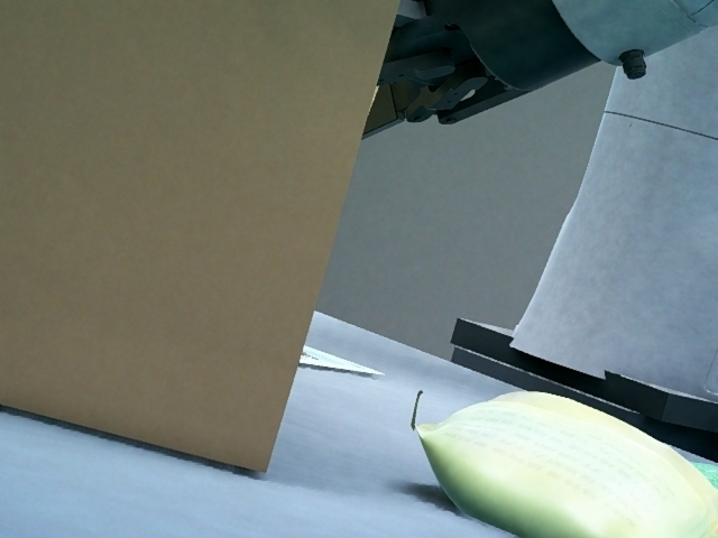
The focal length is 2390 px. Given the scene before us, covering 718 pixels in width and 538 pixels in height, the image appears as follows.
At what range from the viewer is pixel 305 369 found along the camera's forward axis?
0.96m

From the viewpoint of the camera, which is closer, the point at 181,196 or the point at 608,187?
the point at 181,196

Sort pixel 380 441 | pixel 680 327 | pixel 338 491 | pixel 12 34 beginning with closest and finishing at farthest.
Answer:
pixel 12 34, pixel 338 491, pixel 380 441, pixel 680 327

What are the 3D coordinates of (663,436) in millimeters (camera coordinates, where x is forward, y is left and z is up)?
(1262, -161, -89)

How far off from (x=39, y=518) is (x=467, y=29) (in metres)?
0.57

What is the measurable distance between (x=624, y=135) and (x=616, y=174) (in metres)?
0.02

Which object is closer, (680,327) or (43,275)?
(43,275)

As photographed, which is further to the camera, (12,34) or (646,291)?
(646,291)

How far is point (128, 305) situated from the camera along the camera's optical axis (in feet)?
2.06

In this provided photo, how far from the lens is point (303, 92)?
2.049 ft

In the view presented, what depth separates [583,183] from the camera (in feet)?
4.35

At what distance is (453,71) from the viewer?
3.571ft

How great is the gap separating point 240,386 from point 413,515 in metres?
0.06

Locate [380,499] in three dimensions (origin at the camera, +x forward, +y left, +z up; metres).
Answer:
(0.663, -0.006, -0.064)

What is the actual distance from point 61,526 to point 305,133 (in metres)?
0.16

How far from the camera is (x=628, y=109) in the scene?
1.30 metres

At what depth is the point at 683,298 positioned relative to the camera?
1273 millimetres

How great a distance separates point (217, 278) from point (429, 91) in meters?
0.49

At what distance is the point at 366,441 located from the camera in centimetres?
78.5

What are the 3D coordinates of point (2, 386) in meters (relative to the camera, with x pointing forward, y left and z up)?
(0.627, 0.093, -0.031)

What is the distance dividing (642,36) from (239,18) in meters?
0.42

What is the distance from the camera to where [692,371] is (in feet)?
4.17

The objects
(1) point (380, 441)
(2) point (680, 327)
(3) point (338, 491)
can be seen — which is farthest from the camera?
(2) point (680, 327)
